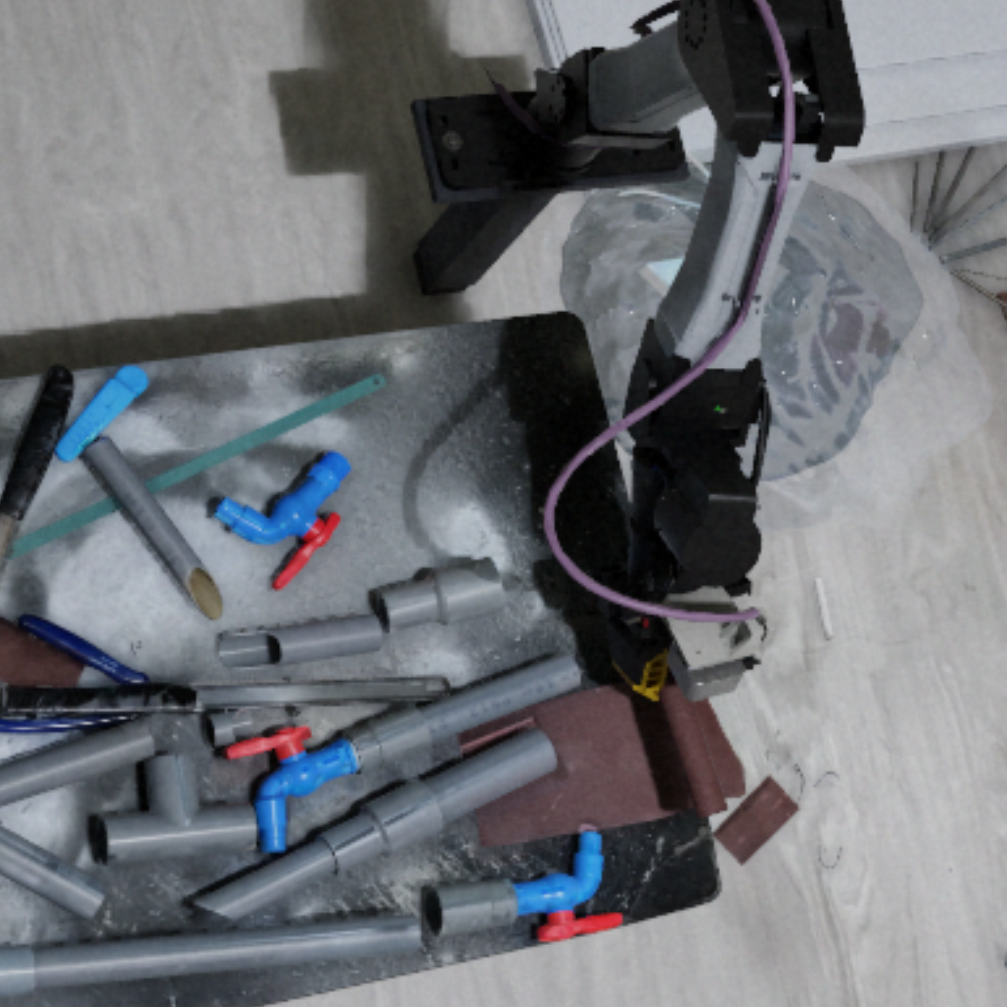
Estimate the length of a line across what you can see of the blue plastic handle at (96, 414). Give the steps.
Actual size ≈ 8.8 cm
Edge pixels: (56, 454), (141, 370)
Size in the image = √((141 - 56)² + (454 - 370)²) = 120 px
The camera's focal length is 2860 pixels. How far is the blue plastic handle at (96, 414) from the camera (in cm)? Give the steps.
Depth = focal length · actual size / size in the image = 2860 · 8.8 / 120 = 209.7 cm
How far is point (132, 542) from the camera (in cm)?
199.1
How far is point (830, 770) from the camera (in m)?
2.477
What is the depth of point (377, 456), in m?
2.082
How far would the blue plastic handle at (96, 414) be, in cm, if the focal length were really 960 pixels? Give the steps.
Depth = focal length · actual size / size in the image = 960 · 8.8 / 120 = 70.4 cm
